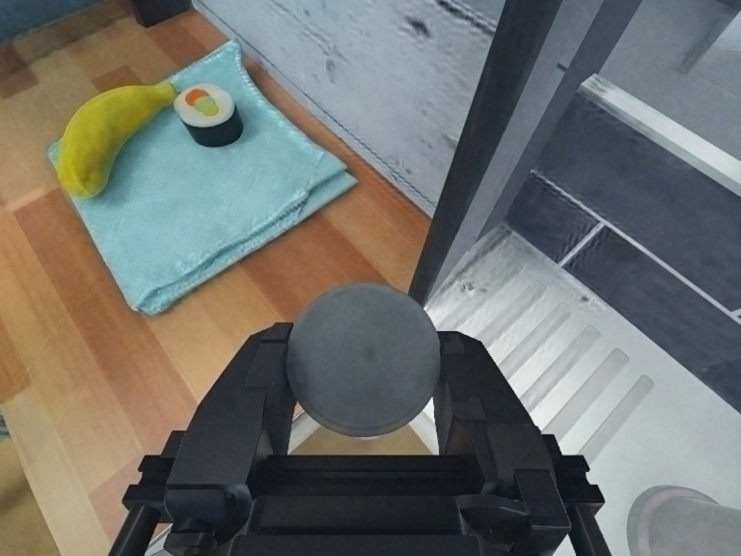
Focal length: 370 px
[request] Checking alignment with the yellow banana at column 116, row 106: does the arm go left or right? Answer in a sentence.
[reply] Measured against the claw, the yellow banana at column 116, row 106 lies left.
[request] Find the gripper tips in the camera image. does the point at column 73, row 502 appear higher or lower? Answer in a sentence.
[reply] The point at column 73, row 502 is lower in the camera image.
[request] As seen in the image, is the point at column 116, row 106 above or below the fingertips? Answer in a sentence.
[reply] In the image, the point at column 116, row 106 is above the fingertips.
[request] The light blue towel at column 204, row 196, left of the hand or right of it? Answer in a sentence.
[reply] With respect to the fingers, the light blue towel at column 204, row 196 is located on the left.
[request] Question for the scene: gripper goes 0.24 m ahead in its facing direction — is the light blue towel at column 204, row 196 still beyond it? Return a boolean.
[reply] False
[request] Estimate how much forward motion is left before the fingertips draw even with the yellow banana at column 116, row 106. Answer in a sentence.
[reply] Only counting the approach direction, the yellow banana at column 116, row 106 is forward of the fingertip plane by 0.168 m.
